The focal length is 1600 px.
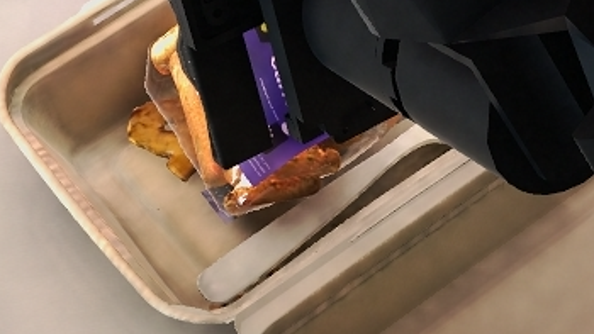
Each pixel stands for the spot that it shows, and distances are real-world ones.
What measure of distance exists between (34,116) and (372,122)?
170 millimetres

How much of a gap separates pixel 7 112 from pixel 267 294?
138 mm

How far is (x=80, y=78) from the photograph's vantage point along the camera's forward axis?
0.682 metres

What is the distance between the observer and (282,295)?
60.1 cm

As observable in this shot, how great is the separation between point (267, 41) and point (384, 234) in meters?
0.101

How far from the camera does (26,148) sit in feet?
2.101

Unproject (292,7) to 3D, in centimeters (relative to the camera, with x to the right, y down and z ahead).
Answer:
(-0.1, -5.2, 52.6)

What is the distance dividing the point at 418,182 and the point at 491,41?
197mm

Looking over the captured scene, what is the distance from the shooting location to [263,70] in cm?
65.2

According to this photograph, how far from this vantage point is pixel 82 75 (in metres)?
0.682

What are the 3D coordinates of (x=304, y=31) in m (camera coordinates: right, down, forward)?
(0.003, -0.045, 0.531)

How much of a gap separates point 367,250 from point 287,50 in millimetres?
110

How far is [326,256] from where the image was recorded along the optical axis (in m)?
0.609

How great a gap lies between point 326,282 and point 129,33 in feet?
0.515

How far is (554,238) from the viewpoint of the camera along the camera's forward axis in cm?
64.8

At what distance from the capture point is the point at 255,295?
1.973 ft

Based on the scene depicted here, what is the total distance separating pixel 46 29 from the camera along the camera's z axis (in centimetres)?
73.6

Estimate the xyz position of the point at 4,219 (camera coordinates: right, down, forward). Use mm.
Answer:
(-125, 22, 678)
